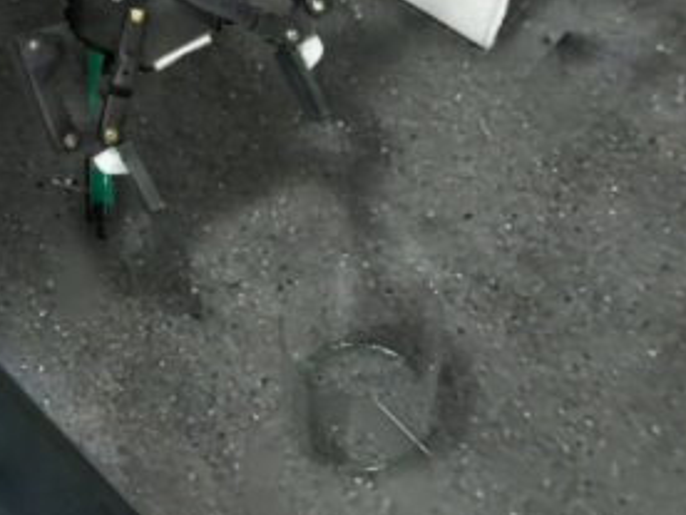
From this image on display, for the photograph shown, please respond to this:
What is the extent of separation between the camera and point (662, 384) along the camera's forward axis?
1.572m

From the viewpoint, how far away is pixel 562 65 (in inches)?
65.70

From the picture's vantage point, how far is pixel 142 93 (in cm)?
165.4

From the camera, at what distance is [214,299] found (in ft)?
5.220

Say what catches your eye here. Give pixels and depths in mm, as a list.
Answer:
- clear cup (351, 406): 1472 mm

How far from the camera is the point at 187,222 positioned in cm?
161.4

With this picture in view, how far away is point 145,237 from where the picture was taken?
160.9 cm

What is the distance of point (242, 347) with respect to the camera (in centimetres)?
157.7

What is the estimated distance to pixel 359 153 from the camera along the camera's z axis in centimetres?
163.8
